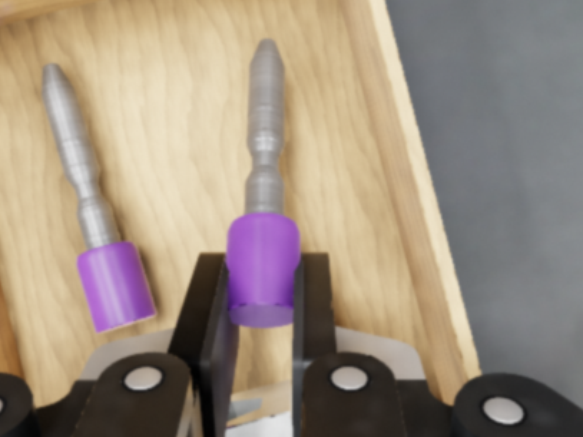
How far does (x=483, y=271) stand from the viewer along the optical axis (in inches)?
6.42

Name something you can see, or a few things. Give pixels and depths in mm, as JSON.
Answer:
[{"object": "purple grey rod", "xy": [271, 288], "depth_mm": 109}]

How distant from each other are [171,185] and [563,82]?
4.09 inches

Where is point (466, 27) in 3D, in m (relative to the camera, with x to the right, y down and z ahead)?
(0.045, -0.049, 0.166)

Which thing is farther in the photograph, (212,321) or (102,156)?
(102,156)

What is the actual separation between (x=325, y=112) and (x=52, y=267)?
7.6 cm

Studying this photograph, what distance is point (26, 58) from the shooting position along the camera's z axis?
0.16 m

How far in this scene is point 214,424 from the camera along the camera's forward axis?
93 mm

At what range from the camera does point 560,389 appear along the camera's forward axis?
16.2 cm

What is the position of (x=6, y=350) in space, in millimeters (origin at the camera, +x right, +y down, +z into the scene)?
(-66, 31, 147)

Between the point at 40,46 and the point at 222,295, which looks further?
the point at 40,46

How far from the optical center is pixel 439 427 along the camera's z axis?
80 millimetres

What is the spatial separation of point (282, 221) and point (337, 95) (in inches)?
1.99

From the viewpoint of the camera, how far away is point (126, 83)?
15.5cm

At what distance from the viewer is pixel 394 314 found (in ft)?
0.50

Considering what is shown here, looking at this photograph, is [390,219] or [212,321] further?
[390,219]

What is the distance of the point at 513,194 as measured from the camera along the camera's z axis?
164 mm

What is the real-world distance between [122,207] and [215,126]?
30 mm
